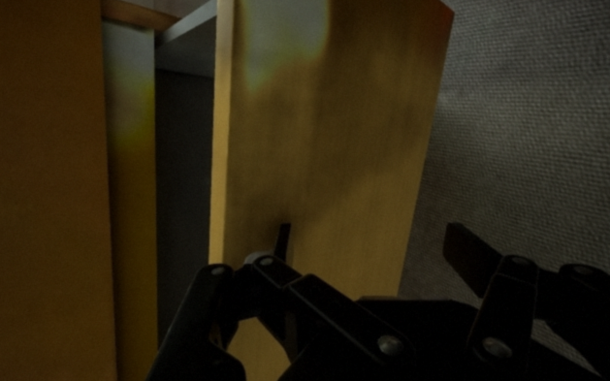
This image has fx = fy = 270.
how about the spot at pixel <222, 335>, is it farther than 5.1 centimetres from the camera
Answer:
yes
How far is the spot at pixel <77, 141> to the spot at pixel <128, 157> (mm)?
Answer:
approx. 51 millimetres
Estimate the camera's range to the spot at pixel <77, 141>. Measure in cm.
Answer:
approx. 23.5 centimetres
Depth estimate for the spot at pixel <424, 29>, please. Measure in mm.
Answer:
approx. 203 millimetres
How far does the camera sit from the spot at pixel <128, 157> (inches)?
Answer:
approx. 11.2 inches
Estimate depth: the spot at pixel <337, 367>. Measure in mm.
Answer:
approx. 67 millimetres
